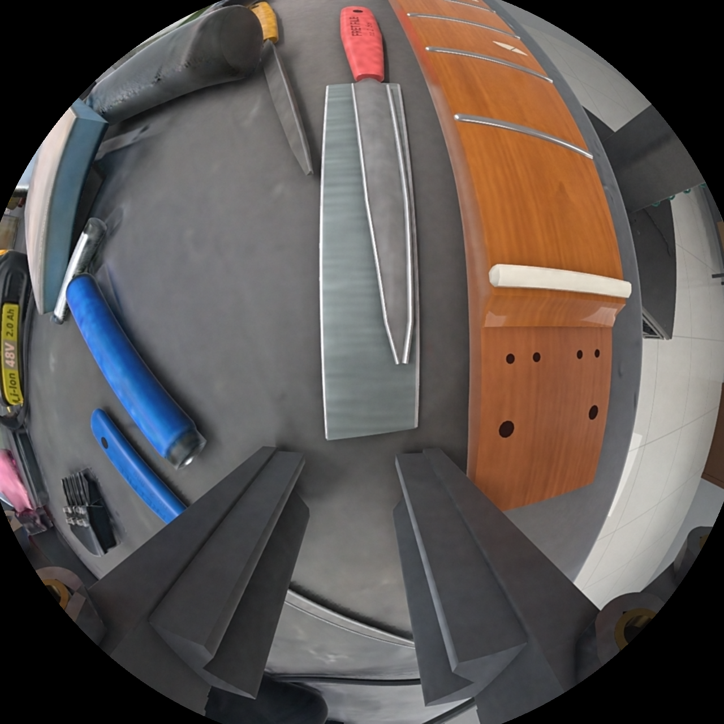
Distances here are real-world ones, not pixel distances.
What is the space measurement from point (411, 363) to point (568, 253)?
0.151 ft

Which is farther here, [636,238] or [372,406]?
[636,238]

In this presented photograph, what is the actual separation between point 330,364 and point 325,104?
88 millimetres

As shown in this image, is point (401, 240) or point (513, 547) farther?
point (401, 240)

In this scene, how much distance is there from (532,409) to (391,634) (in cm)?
12.0

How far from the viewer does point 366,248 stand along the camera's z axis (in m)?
0.065

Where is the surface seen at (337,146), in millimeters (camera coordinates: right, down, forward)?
(-7, -64, 62)

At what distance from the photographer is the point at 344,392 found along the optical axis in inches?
2.68

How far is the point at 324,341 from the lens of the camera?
0.067 m

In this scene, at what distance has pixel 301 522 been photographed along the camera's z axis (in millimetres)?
60

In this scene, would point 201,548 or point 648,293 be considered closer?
point 201,548

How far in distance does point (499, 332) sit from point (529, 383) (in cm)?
1.3

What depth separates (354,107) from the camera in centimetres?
5.7

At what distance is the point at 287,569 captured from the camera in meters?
0.042

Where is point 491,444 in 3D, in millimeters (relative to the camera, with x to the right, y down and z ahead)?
(28, 18, 51)

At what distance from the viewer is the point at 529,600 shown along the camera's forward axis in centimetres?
1.7

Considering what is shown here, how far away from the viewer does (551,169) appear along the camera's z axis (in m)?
0.038
